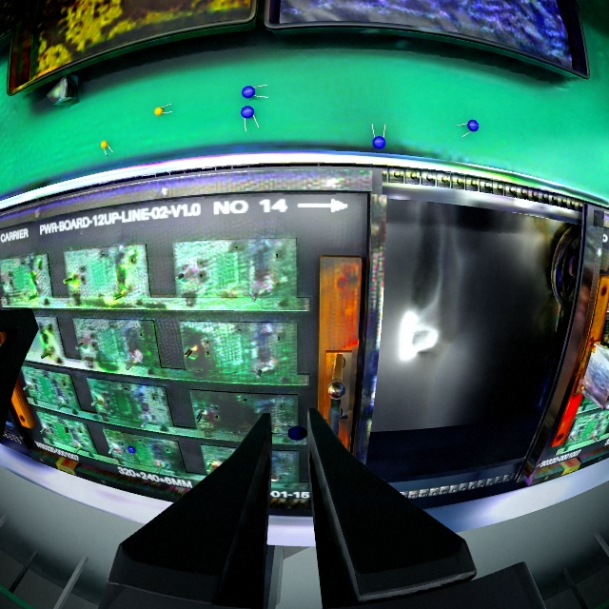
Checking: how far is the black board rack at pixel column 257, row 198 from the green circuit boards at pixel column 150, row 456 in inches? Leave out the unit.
7.8

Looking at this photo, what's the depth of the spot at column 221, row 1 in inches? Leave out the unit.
4.0

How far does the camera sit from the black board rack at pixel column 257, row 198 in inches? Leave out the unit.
6.0

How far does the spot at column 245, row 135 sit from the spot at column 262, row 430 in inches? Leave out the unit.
5.4

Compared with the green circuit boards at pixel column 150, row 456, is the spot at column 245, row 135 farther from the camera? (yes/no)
no

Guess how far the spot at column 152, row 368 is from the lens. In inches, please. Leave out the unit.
7.0

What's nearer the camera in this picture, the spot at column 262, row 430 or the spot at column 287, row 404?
spot at column 262, row 430

